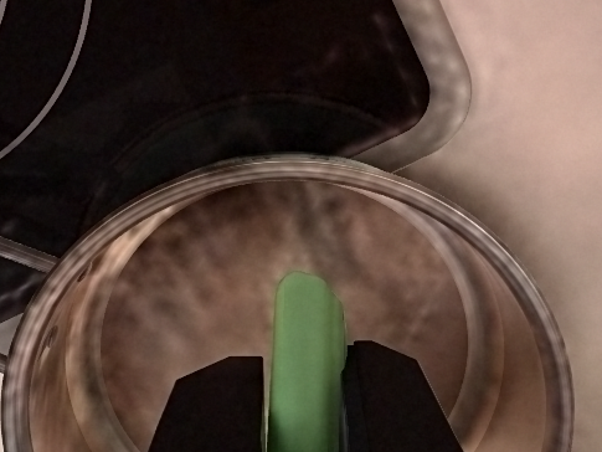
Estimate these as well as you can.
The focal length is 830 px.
### What depth does the camera see pixel (52, 419) at?
That's 15.7cm.

### From this vantage point, how far off is pixel (274, 361)?
That's 11.6cm.

### If I'm looking through this camera, how far away is pixel (567, 85)?
I'd estimate 16.3cm.

### Depth estimate for pixel (1, 214), please.
Around 16.0cm.

### Would you say pixel (157, 135) lies more than 26cm from where the camera is? Answer yes or no.
No

### is pixel (400, 67) further away than 6cm from cam
Answer yes or no.
Yes

### How far is it from pixel (567, 85) over to pixel (380, 78)?
About 3.8cm apart.

